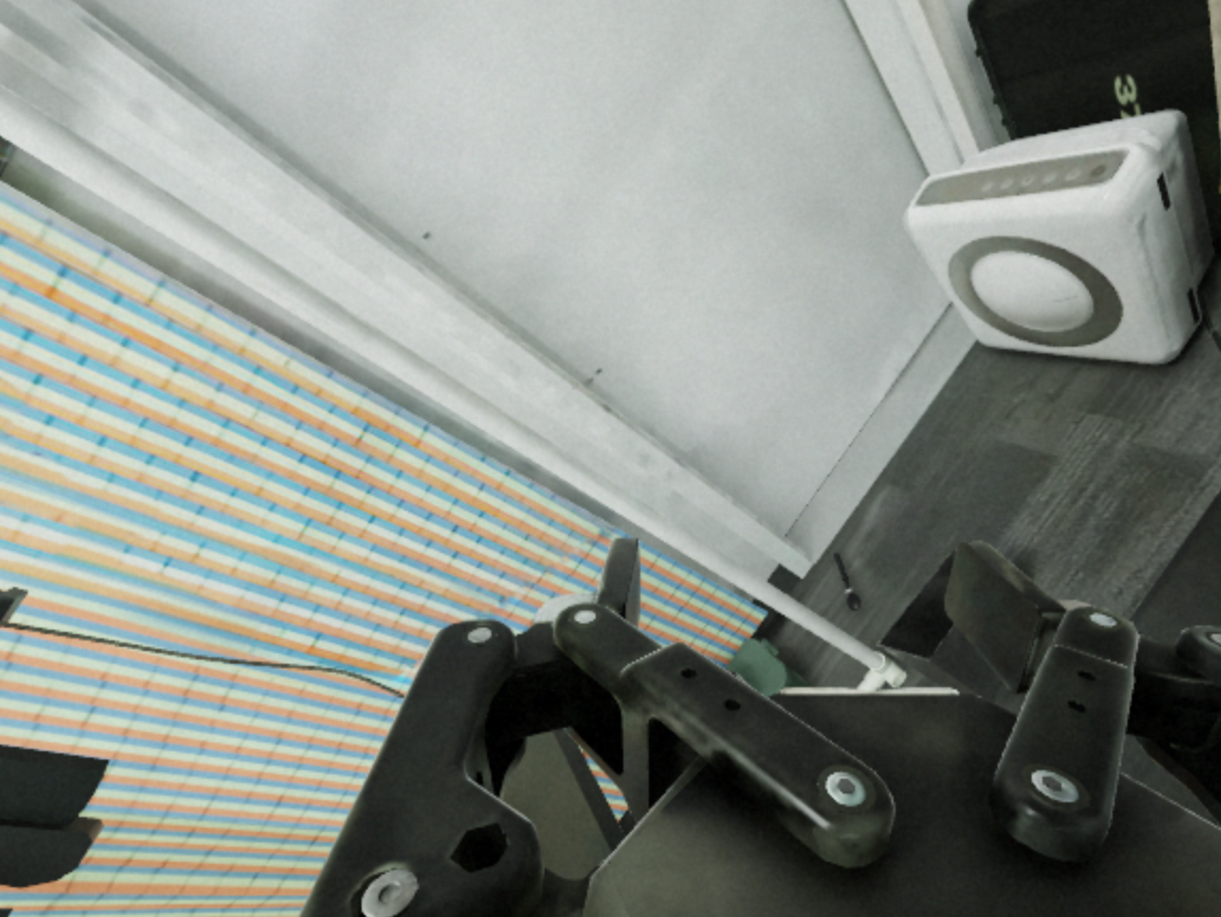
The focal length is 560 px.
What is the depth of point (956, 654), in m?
0.933
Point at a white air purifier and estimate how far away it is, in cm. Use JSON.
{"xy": [1058, 264], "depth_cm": 98.8}
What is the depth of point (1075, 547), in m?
1.081
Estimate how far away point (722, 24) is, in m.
0.991
